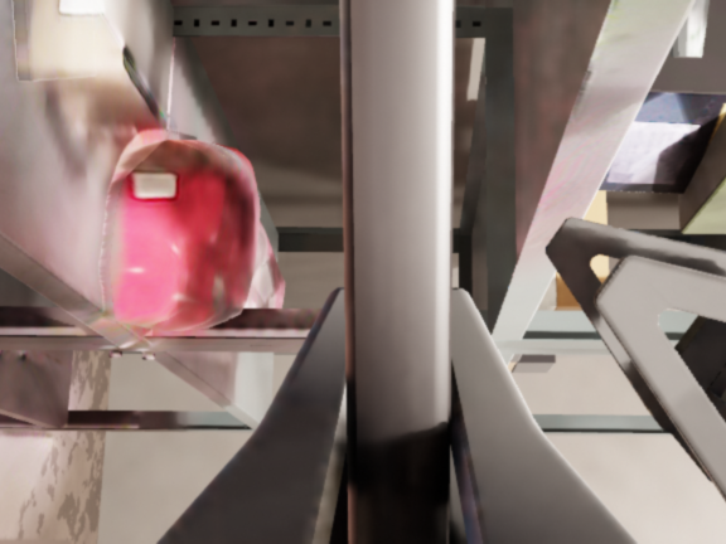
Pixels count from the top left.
Question: how much deeper in the frame is the point at (x=470, y=190) than the point at (x=160, y=197)
Answer: 0.863 metres.

Question: Report the depth value at the point at (x=304, y=14).
Answer: 1.207 metres.

Question: Compute the depth of the point at (x=226, y=158) in camera coordinates.
Answer: 1.046 metres.

Question: Estimate how far the point at (x=304, y=14) lies from the point at (x=451, y=174) in the physical scene.
Answer: 1.144 metres.

Question: Estimate the camera's range to the point at (x=577, y=285).
Answer: 0.357 metres.

Question: Camera-to-point at (x=451, y=174) range?
Answer: 0.100 metres.

